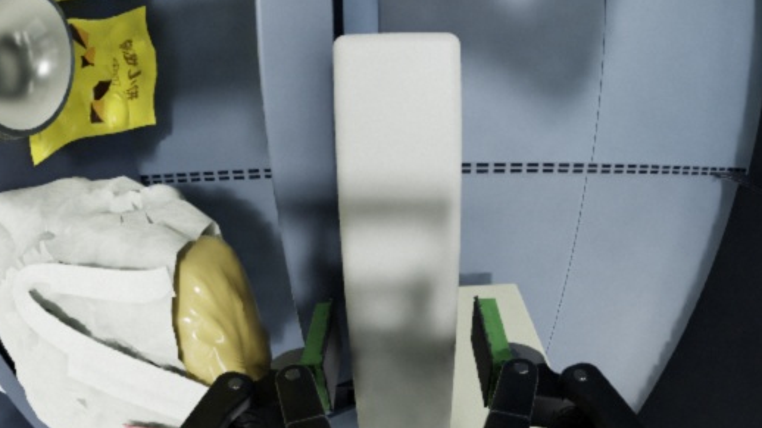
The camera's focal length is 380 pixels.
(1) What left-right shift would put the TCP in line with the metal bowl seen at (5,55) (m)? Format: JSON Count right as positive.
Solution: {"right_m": -0.360}
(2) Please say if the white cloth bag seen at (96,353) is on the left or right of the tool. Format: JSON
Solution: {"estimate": "left"}
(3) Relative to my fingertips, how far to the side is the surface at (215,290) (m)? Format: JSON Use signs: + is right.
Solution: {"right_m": -0.134}
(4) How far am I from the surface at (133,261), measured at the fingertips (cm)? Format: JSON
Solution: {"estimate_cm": 20.0}
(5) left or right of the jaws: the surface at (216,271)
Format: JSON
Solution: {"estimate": "left"}
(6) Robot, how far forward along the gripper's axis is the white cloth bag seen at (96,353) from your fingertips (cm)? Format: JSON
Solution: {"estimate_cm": 1.0}
